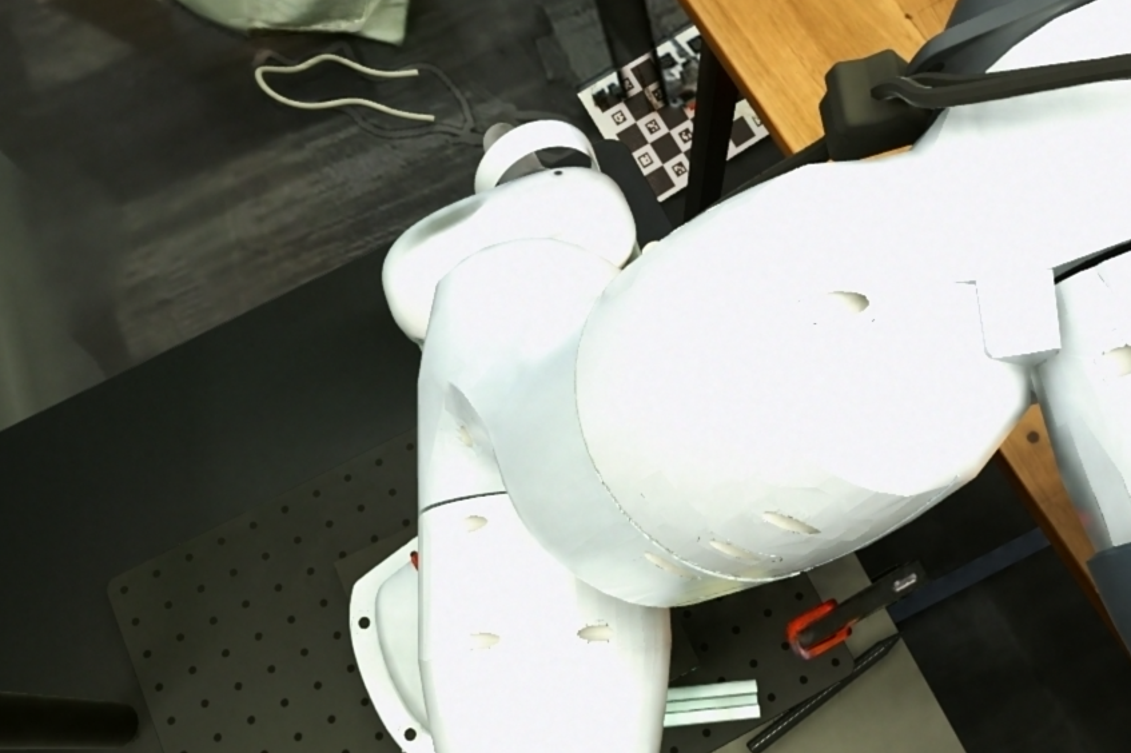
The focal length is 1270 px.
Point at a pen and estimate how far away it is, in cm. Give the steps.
Location: (875, 657)
Edge pixels: (750, 750), (903, 631)
Size in pixels = √((903 − 750)² + (750 − 631)²) = 194 px
Actual size ≈ 13.8 cm
Depth = focal length × actual size / size in pixels = 1270 × 13.8 / 194 = 90.3 cm
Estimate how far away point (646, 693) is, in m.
0.52
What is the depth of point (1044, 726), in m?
1.66
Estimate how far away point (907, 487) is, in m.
0.32
